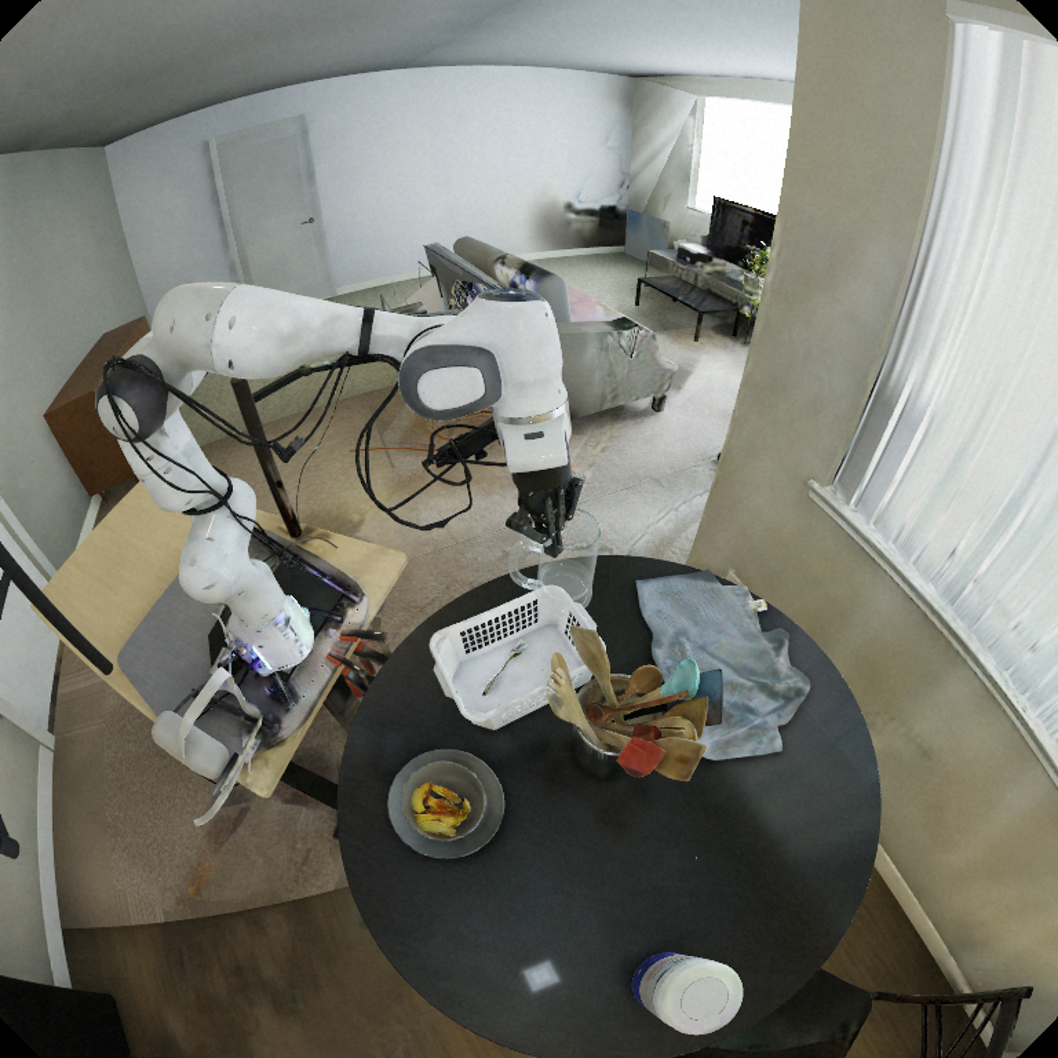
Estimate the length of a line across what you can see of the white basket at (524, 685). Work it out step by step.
Actual size ~ 29.8 cm
Edge pixels: (443, 691), (590, 618)
Size in the image = sqrt((590 - 443)**2 + (691 - 618)**2) = 164 px
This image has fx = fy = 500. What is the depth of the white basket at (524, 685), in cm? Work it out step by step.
Distance from the camera = focal length * actual size / size in the image = 500 * 29.8 / 164 = 90.9 cm
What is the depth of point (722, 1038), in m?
0.442
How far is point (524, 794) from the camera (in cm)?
77.9
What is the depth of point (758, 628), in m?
0.998
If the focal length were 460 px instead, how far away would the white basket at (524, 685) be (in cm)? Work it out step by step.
Distance from the camera = focal length * actual size / size in the image = 460 * 29.8 / 164 = 83.6 cm
